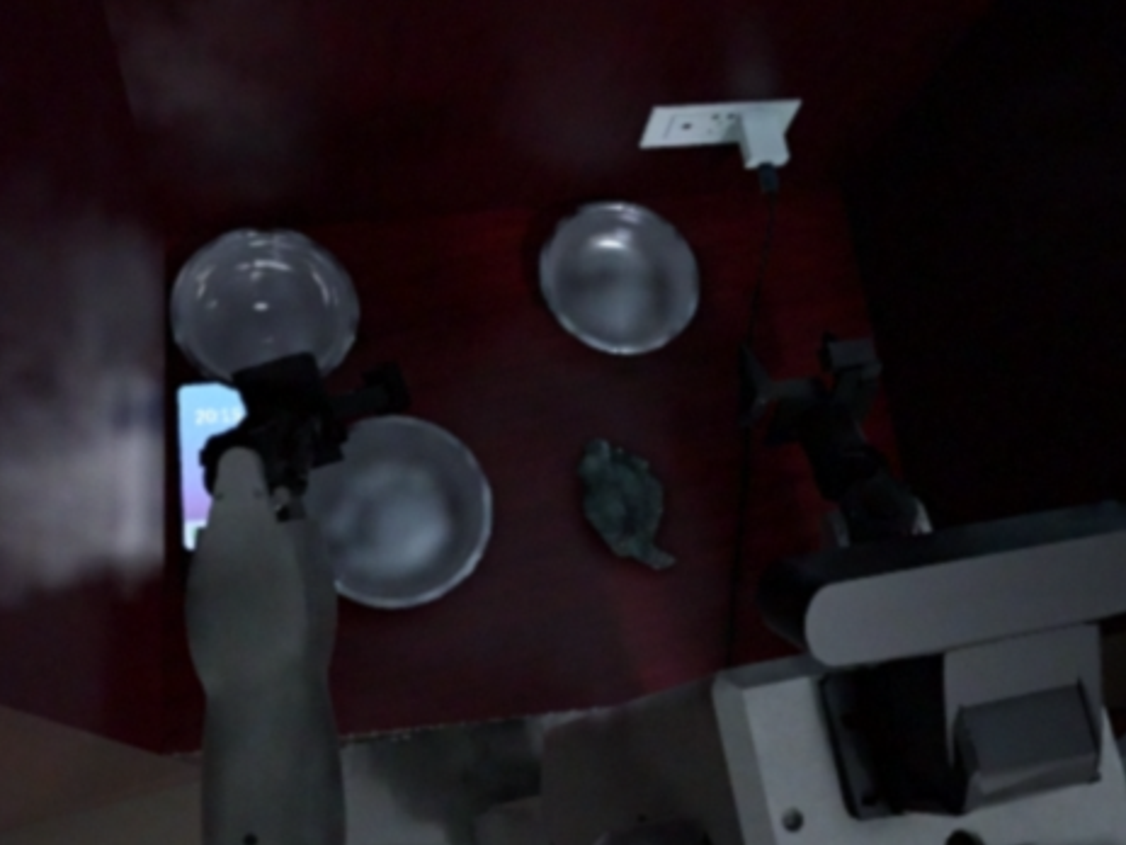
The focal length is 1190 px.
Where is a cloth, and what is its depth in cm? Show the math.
Location: (620, 481)
Edges: (613, 449), (634, 557)
Span in the image = √((634 − 613)² + (557 − 449)²) = 110 px
Actual span ≈ 11.6 cm
Depth = focal length × actual span ÷ span in the image = 1190 × 11.6 ÷ 110 = 125.5 cm
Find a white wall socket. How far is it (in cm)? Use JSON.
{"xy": [683, 125], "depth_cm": 120.2}
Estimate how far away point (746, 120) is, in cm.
119.7
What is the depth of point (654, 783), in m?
0.612
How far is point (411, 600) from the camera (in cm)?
111.6
